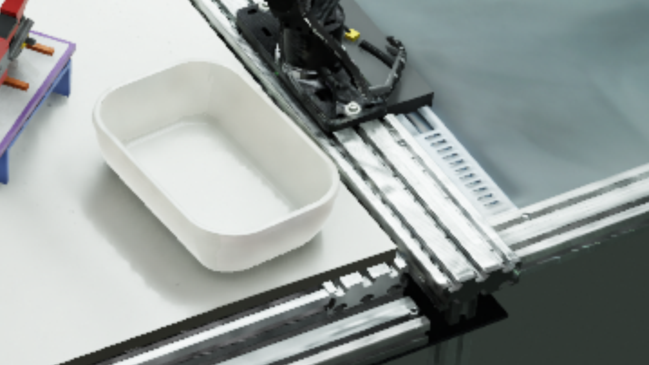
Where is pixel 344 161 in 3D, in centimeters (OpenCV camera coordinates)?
(2.0, -2.0, 321.5)

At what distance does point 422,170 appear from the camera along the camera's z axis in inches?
126.52

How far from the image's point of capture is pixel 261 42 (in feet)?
10.866

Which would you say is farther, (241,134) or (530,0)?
(530,0)

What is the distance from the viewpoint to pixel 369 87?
128.74 inches

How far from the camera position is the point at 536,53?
3.372 meters

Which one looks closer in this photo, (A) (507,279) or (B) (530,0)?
(A) (507,279)

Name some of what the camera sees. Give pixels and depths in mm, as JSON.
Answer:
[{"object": "white tray", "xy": [208, 132], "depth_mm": 3230}]

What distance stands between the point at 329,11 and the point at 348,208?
210 millimetres

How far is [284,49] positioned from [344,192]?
0.176 metres

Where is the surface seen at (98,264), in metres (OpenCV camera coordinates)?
(-0.212, 0.077, 3.084)

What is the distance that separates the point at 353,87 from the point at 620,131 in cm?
27.4

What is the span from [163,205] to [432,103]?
35.6 cm

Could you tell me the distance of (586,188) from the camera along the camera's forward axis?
126.57 inches

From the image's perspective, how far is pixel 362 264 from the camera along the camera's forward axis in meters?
3.121

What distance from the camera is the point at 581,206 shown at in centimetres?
319.5

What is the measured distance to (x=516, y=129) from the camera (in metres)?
3.281

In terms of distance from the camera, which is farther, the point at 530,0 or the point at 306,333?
the point at 530,0
